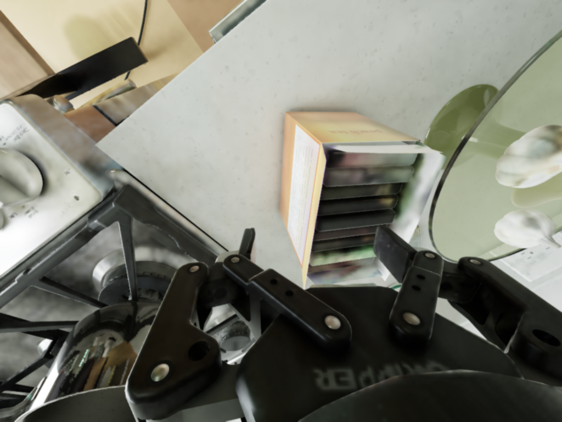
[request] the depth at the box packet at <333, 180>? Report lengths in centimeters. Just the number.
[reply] 16.2
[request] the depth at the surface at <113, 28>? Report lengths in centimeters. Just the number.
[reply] 80.8
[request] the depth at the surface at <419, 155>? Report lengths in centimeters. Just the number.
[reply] 17.4
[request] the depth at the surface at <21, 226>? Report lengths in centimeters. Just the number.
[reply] 22.4
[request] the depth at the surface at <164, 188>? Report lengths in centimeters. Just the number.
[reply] 26.2
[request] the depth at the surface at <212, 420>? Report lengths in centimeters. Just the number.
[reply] 6.3
